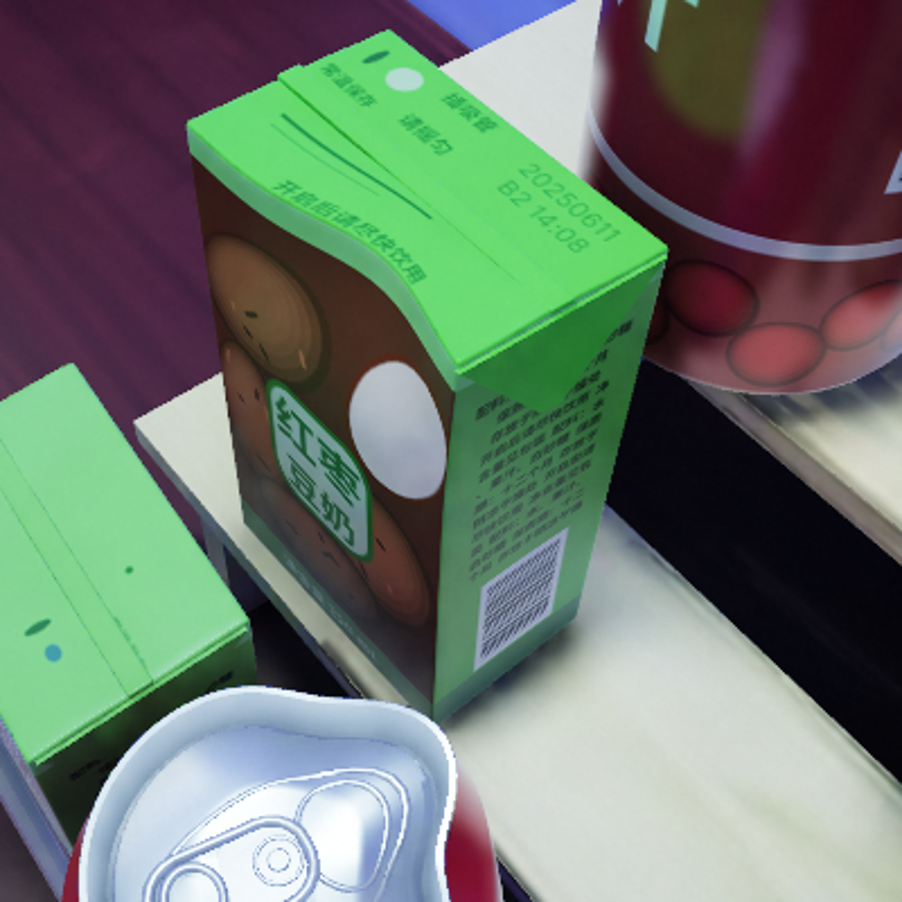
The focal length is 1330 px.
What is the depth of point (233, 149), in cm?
19.7
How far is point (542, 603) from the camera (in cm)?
25.0
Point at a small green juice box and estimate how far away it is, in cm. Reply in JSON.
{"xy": [23, 537], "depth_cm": 22.4}
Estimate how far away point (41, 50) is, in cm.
47.3
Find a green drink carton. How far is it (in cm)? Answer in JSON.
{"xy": [497, 285], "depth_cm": 18.0}
